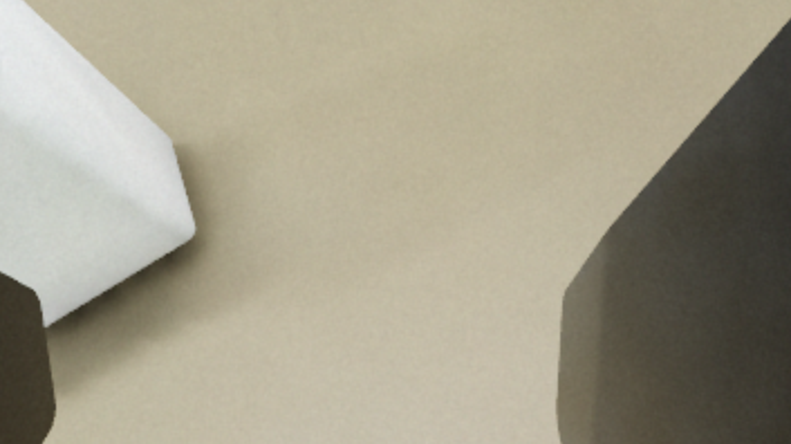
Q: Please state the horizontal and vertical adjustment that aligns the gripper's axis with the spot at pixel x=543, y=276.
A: The alignment correction needed for the spot at pixel x=543, y=276 in the gripper's frame is 41 mm to the right and 81 mm down.
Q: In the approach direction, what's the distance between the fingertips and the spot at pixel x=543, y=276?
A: The fingertips would draw even with the spot at pixel x=543, y=276 after a forward move of 153 mm.
